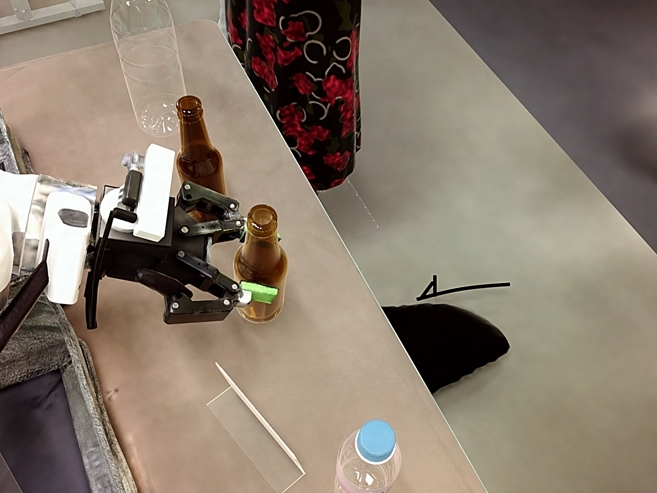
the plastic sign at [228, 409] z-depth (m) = 0.7
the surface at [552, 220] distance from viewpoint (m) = 1.9
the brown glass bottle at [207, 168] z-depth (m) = 0.7
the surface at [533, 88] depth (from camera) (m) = 2.3
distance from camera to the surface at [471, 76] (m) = 2.3
